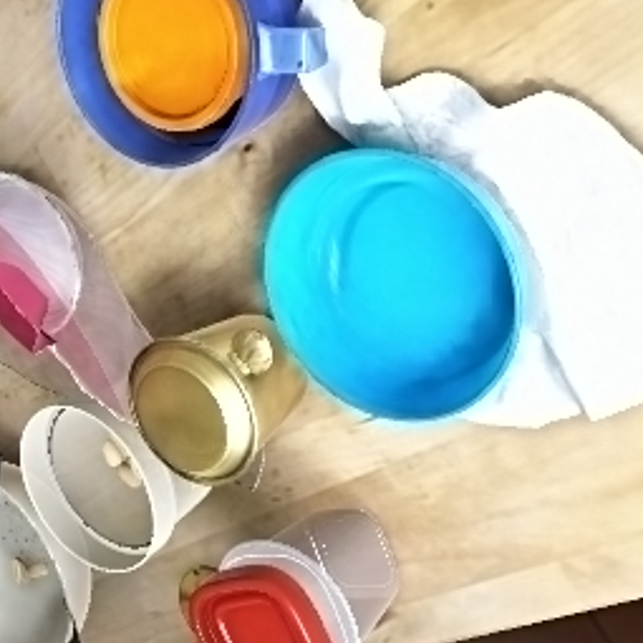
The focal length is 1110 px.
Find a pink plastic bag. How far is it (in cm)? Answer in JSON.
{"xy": [69, 283], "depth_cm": 56.8}
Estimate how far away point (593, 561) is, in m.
0.477
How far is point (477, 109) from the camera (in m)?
0.427
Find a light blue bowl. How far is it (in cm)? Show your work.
Position in the image: (422, 316)
Opposite edges: (366, 413), (417, 156)
Apparent size = √((417 - 366)² + (413 - 156)²) = 262 px
Physical size ≈ 11.0 cm
Depth = focal length · physical size / apparent size = 1110 · 11.0 / 262 = 46.6 cm
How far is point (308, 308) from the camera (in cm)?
49.6
